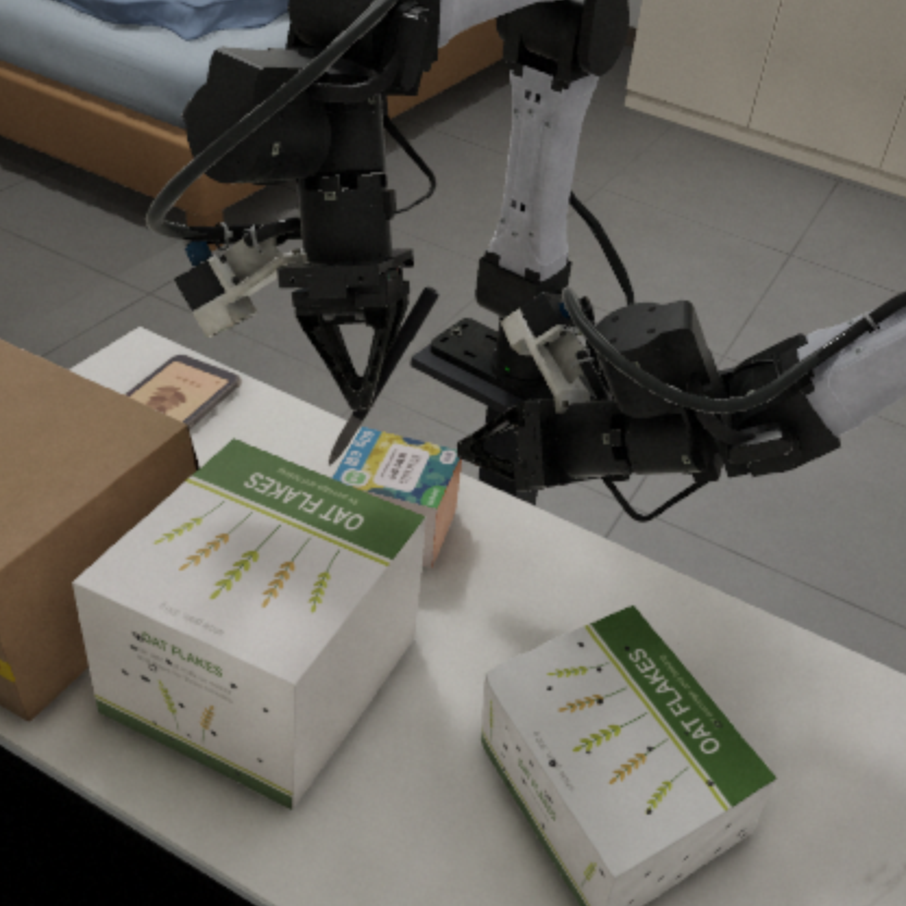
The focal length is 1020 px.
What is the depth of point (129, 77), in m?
2.30
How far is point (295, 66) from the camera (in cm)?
57.6
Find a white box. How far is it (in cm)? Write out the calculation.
Location: (600, 717)
Endpoints: (549, 640), (696, 870)
Size in pixels = sqrt((696 - 549)^2 + (870 - 640)^2) = 273 px
Actual size ≈ 17.8 cm
Depth = focal length * actual size / size in pixels = 1020 * 17.8 / 273 = 66.5 cm
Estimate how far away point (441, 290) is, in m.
2.48
